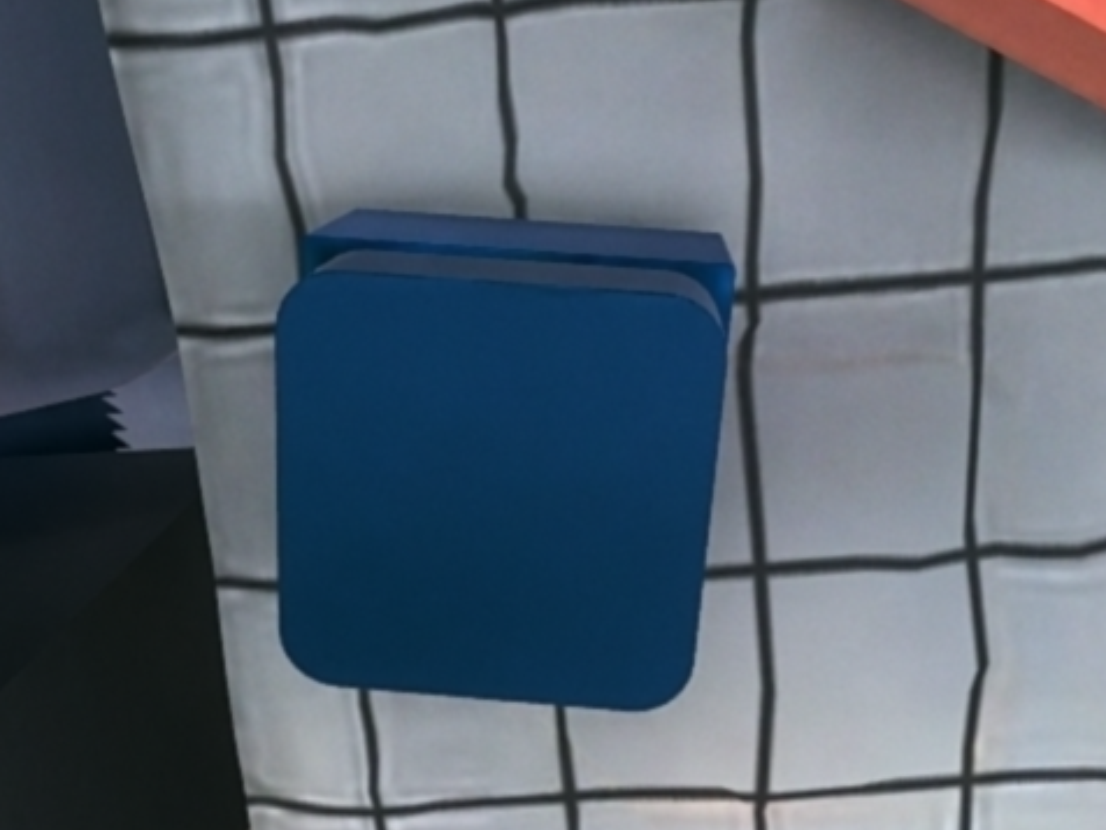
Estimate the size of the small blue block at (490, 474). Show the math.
Real size: about 7.3 cm
Opposite edges: (471, 697), (512, 218)
Size in pixels = sqrt((512 - 471)^2 + (697 - 218)^2) = 481 px
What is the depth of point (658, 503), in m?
0.185
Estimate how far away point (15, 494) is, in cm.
55.0
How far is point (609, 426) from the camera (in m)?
0.182
